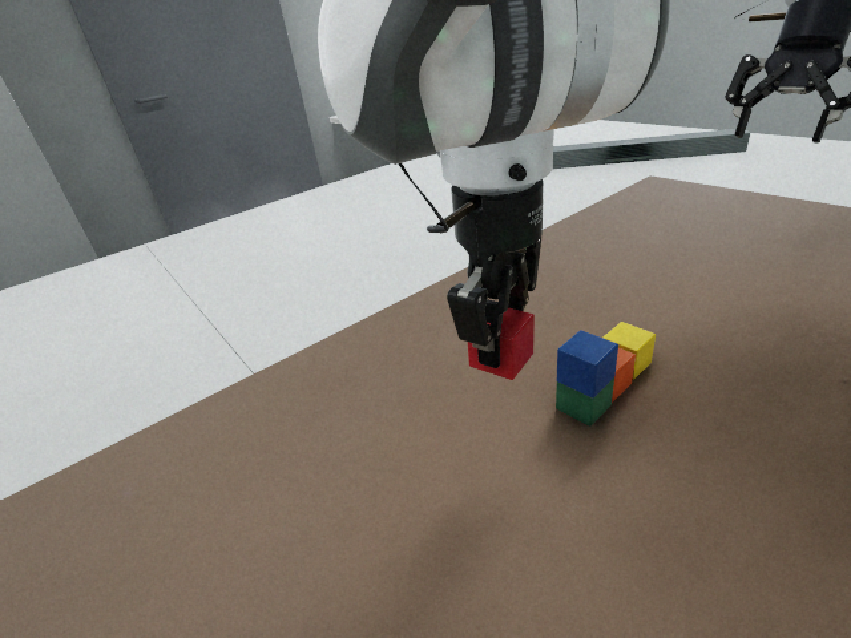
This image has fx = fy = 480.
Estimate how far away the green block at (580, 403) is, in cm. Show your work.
Actual size: about 6.7 cm
Endpoints: (555, 405), (611, 401)
Size in pixels = sqrt((611 - 555)^2 + (405 - 401)^2) = 56 px
Depth = focal length * actual size / size in pixels = 480 * 6.7 / 56 = 57.4 cm
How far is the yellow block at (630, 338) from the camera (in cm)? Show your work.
Actual size: about 6.6 cm
Endpoints: (620, 323), (648, 364)
Size in pixels = sqrt((648 - 620)^2 + (364 - 323)^2) = 50 px
Depth = focal length * actual size / size in pixels = 480 * 6.6 / 50 = 63.4 cm
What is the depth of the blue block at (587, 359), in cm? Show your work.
Actual size: about 6.8 cm
Endpoints: (574, 389), (598, 336)
Size in pixels = sqrt((598 - 574)^2 + (389 - 336)^2) = 58 px
Depth = focal length * actual size / size in pixels = 480 * 6.8 / 58 = 56.3 cm
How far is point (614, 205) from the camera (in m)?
1.149
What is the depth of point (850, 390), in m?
0.583
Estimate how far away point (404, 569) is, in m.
0.462
